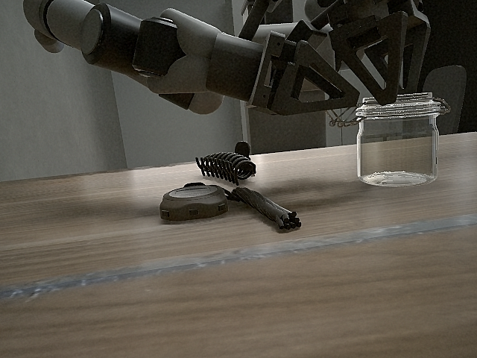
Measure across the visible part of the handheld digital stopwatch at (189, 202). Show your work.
True size ≈ 5.8 cm
Opposite edges: (159, 206), (226, 199)
Size in the image = √((226 - 159)² + (206 - 199)²) = 67 px
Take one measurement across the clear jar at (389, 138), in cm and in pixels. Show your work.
True size ≈ 8.0 cm
Opposite edges: (387, 104), (394, 186)
Size in the image = √((394 - 387)² + (186 - 104)²) = 82 px
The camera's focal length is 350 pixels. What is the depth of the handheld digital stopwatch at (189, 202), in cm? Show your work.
Distance = focal length · true size / size in the image = 350 · 5.8 / 67 = 30.3 cm
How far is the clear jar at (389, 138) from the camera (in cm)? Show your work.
Distance = focal length · true size / size in the image = 350 · 8.0 / 82 = 34.1 cm
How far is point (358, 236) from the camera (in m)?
0.233
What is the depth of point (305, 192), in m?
0.361
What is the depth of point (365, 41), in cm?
33.1
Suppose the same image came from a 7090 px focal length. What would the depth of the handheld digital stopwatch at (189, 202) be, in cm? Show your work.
Distance = focal length · true size / size in the image = 7090 · 5.8 / 67 = 613.8 cm
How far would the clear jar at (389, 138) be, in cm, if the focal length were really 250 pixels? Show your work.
Distance = focal length · true size / size in the image = 250 · 8.0 / 82 = 24.4 cm
